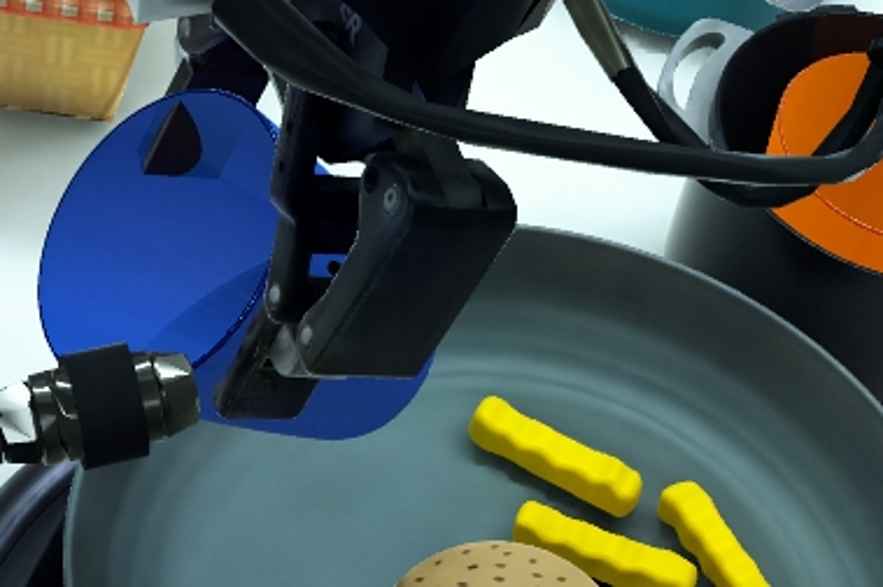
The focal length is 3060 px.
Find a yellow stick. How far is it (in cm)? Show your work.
Pixel: (548, 462)
Opposite edges: (473, 414), (638, 498)
Span in pixels = √((638 − 473)² + (498 − 414)²) = 185 px
Physical span ≈ 5.3 cm
Depth = focal length × physical span / span in pixels = 3060 × 5.3 / 185 = 87.7 cm
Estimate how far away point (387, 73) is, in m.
0.652
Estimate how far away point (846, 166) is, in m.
0.571
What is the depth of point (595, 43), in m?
0.606
